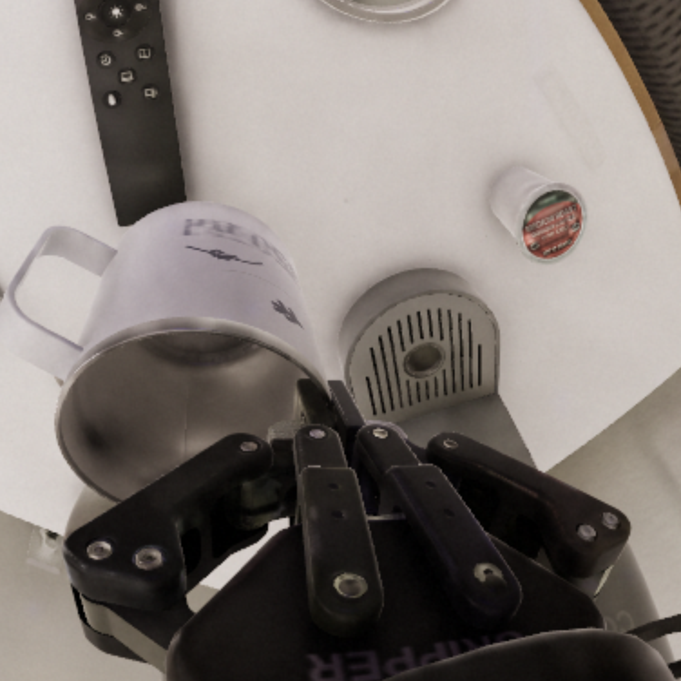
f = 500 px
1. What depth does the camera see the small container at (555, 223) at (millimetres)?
About 255 mm.
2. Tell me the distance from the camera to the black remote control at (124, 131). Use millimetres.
About 210 mm.
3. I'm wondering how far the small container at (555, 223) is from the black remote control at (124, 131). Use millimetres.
About 226 mm.
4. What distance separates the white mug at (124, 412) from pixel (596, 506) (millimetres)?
About 170 mm.
